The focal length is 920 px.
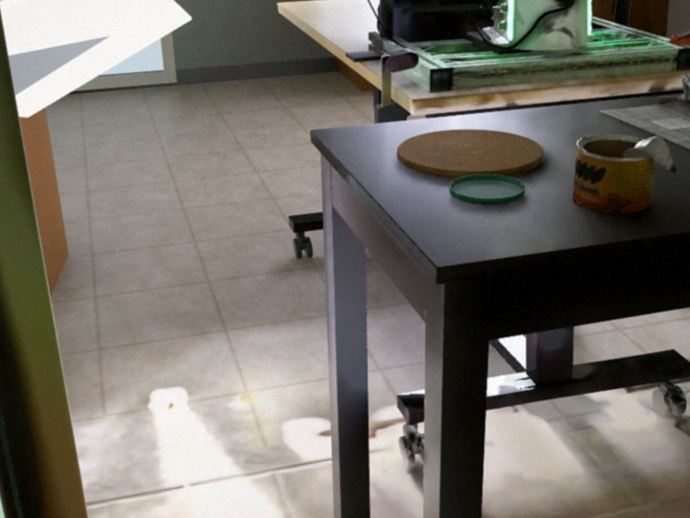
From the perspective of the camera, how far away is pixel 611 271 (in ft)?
3.05

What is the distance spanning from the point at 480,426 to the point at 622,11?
4.219 feet

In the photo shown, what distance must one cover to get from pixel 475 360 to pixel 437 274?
11.7 centimetres

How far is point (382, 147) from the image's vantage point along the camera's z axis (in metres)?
1.22

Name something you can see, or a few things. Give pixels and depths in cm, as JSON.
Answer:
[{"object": "round cork trivet", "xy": [508, 154], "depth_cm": 114.2}, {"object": "opened food can", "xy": [628, 174], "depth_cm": 95.4}, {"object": "green round lid", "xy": [501, 194], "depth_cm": 103.3}]

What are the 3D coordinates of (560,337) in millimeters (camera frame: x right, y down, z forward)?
(420, 153, 1788)

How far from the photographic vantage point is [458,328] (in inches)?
35.62

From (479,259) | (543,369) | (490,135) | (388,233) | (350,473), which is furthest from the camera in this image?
(543,369)

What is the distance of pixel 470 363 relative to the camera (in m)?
0.93

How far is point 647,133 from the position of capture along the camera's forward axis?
1244mm

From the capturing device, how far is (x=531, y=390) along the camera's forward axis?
5.927 ft

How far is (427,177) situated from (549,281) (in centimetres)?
24.4

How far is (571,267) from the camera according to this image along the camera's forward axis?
0.92m

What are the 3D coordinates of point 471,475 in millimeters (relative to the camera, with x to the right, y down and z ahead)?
(136, 232, 982)

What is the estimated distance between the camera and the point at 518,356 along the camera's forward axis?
1.94 metres

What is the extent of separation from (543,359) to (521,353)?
155 mm

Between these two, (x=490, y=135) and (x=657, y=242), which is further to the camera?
(x=490, y=135)

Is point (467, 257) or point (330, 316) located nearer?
point (467, 257)
